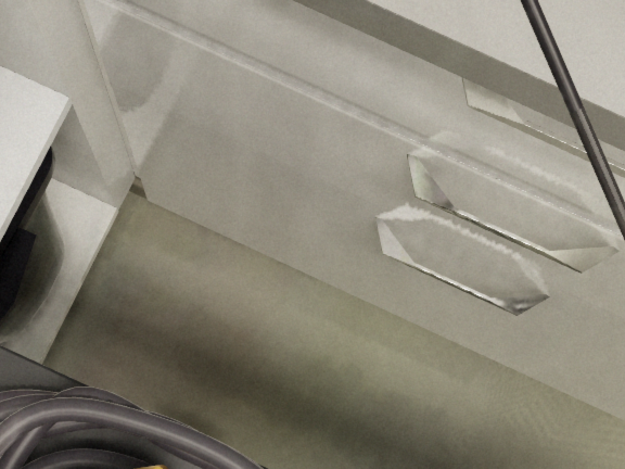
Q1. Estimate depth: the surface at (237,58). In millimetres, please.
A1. 777

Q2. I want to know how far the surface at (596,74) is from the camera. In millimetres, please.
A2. 541

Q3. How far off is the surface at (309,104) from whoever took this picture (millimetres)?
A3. 795

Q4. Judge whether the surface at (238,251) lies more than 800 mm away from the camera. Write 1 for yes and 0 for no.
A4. 1

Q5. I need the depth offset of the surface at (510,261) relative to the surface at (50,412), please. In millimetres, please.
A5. 505

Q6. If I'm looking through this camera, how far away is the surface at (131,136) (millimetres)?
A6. 1095

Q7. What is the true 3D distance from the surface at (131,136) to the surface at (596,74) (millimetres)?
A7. 628

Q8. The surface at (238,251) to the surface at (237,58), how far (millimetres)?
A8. 683

